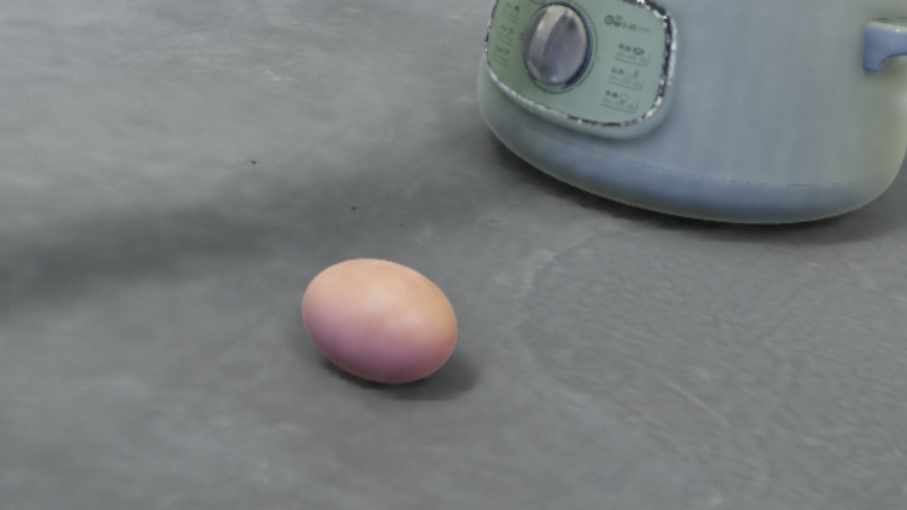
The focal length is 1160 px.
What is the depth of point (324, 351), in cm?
41.2
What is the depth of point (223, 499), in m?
0.346
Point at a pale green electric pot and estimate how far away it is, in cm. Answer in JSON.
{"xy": [809, 66], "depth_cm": 55.7}
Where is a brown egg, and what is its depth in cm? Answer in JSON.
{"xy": [383, 334], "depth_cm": 39.7}
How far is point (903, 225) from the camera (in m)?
0.655
